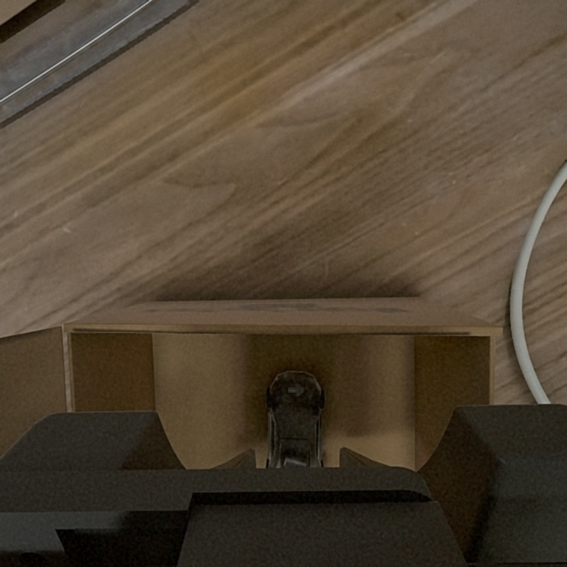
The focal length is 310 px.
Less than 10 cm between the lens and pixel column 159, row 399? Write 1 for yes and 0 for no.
0

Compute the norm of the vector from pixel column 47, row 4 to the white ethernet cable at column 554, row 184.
28 cm

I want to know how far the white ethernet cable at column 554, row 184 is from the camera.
16 cm

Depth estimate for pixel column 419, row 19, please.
16 cm

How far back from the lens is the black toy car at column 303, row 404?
15 cm

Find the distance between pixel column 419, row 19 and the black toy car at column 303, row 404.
20 cm

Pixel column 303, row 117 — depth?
16 cm

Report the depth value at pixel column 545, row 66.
16 cm

